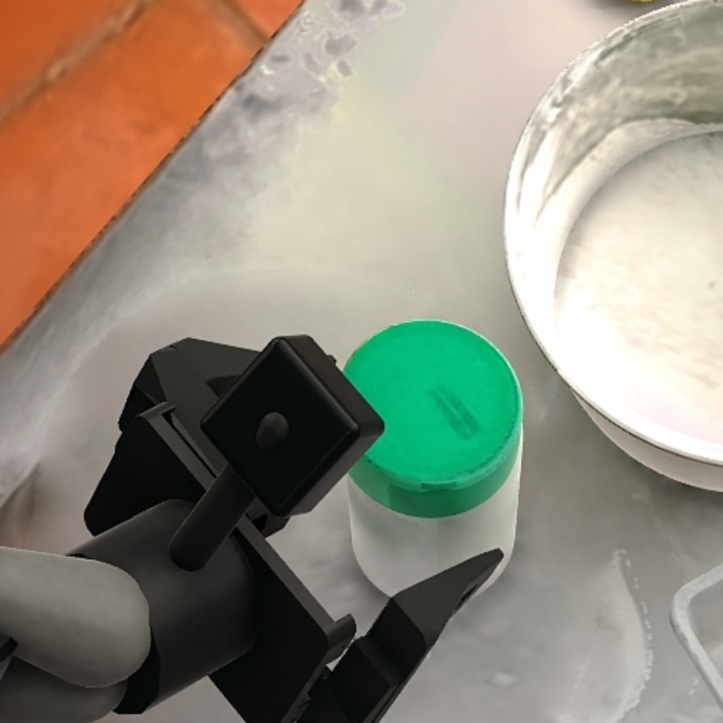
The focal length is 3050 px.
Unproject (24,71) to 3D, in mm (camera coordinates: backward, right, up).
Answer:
(-2081, -230, 198)

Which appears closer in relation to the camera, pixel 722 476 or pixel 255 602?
pixel 255 602

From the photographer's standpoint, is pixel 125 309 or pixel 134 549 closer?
pixel 134 549

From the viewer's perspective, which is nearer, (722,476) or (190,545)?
(190,545)

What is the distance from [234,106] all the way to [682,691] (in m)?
0.30

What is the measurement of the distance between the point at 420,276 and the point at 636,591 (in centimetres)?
15.2

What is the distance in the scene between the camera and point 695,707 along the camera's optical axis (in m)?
1.13

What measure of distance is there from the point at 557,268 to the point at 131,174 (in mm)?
917

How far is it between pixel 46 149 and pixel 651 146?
939mm

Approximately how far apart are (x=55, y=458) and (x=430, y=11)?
239mm

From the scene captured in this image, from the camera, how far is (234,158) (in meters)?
1.22

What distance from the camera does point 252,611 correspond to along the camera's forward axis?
985mm

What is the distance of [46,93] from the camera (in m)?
2.08

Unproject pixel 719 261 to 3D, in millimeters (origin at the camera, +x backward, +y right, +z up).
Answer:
(-1172, 138, 39)

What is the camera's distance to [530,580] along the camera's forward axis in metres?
1.15

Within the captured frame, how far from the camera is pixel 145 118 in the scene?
206.5cm

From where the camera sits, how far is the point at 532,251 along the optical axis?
1.10 meters

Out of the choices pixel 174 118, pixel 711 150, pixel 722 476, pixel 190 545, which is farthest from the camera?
pixel 174 118

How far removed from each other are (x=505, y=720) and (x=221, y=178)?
0.811ft

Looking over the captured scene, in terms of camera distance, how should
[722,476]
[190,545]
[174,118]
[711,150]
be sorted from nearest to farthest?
[190,545], [722,476], [711,150], [174,118]

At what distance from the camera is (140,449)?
1.00 metres

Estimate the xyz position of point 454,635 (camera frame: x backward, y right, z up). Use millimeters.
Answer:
(-1142, 35, -103)

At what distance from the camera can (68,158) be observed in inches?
80.97
